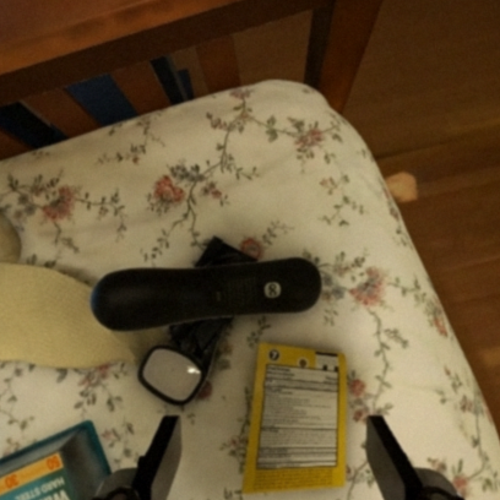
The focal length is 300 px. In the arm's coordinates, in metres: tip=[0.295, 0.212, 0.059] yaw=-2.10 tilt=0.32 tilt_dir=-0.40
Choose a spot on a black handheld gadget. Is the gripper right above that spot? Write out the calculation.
Black handheld gadget: pixel (294, 284)
Going straight down, the gripper lands at: (272, 369)
Offset right in the image ≈ 0.019 m
Offset up in the image ≈ 0.072 m
Image right, in the arm's axes = (cos(yaw), sin(yaw)) = (cos(-2.10), sin(-2.10)) = (-0.505, -0.863)
Image up, in the arm's axes = (-sin(yaw), cos(yaw)) = (0.863, -0.505)
Move = offset right · image right + offset up · image up = 0.019 · (-0.505, -0.863) + 0.072 · (0.863, -0.505) = (0.053, -0.053) m
Target = tip + move = (0.295, 0.212) + (0.053, -0.053) = (0.348, 0.159) m
Distance to move = √(0.053² + (-0.053)²) = 0.075 m
Lined up (within 0.02 m)? 0.075 ≥ 0.02, so no
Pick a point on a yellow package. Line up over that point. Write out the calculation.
Yellow package: pixel (284, 434)
Going straight down, the gripper lands at: (272, 369)
Offset right in the image ≈ 0.010 m
Offset up in the image ≈ -0.050 m
Image right, in the arm's axes = (cos(yaw), sin(yaw)) = (cos(-2.10), sin(-2.10)) = (-0.505, -0.863)
Image up, in the arm's axes = (-sin(yaw), cos(yaw)) = (0.863, -0.505)
Move = offset right · image right + offset up · image up = 0.010 · (-0.505, -0.863) + (-0.050) · (0.863, -0.505) = (-0.048, 0.017) m
Target = tip + move = (0.295, 0.212) + (-0.048, 0.017) = (0.247, 0.229) m
Distance to move = √((-0.048)² + 0.017²) = 0.051 m
Already lined up (within 0.02 m)? 0.051 ≥ 0.02, so no
